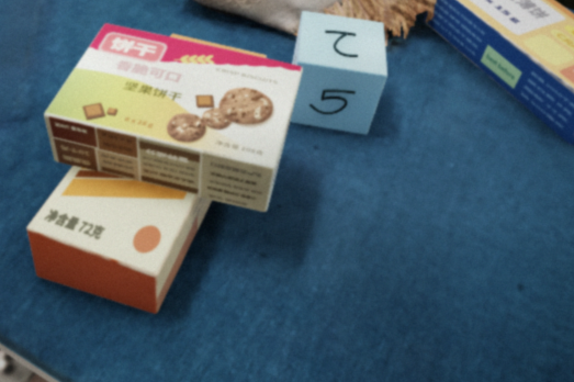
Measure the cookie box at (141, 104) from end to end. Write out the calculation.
Physical size ≈ 15.0 cm
Edge pixels: (62, 85), (285, 140)
Apparent size = √((285 - 62)² + (140 - 85)²) = 230 px
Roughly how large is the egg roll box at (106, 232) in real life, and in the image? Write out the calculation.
Physical size ≈ 9.9 cm
Edge pixels: (38, 210), (184, 257)
Apparent size = √((184 - 38)² + (257 - 210)²) = 153 px
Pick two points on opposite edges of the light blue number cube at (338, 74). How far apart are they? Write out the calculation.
Physical size ≈ 9.5 cm
Edge pixels: (329, 128), (348, 17)
Apparent size = √((348 - 329)² + (128 - 17)²) = 113 px
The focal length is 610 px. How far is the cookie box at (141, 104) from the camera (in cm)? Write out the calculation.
Distance from the camera = focal length × physical size / apparent size = 610 × 15.0 / 230 = 39.8 cm
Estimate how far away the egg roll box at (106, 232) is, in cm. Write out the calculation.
Distance from the camera = focal length × physical size / apparent size = 610 × 9.9 / 153 = 39.5 cm
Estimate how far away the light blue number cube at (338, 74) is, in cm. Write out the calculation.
Distance from the camera = focal length × physical size / apparent size = 610 × 9.5 / 113 = 51.3 cm
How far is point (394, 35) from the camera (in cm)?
62.3
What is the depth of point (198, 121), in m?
0.389
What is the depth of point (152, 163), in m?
0.392
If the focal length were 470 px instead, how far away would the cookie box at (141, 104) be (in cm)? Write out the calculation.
Distance from the camera = focal length × physical size / apparent size = 470 × 15.0 / 230 = 30.7 cm
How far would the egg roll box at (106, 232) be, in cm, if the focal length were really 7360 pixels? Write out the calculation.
Distance from the camera = focal length × physical size / apparent size = 7360 × 9.9 / 153 = 476.2 cm
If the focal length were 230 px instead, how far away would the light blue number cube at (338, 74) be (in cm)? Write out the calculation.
Distance from the camera = focal length × physical size / apparent size = 230 × 9.5 / 113 = 19.3 cm
